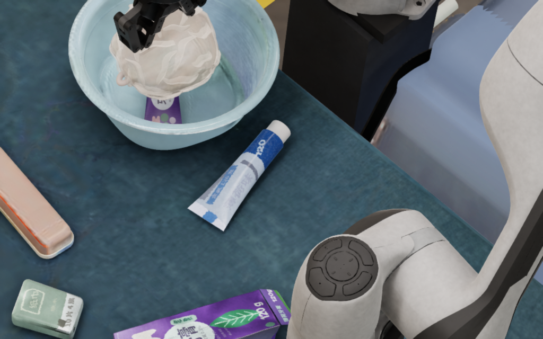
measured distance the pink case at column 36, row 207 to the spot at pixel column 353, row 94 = 53 cm
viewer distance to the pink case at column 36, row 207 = 252 cm
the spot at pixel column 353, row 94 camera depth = 284 cm
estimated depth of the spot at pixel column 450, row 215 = 258 cm
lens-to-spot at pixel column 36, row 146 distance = 260 cm
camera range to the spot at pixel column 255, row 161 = 257 cm
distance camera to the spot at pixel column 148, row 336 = 242 cm
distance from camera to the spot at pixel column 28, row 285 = 245 cm
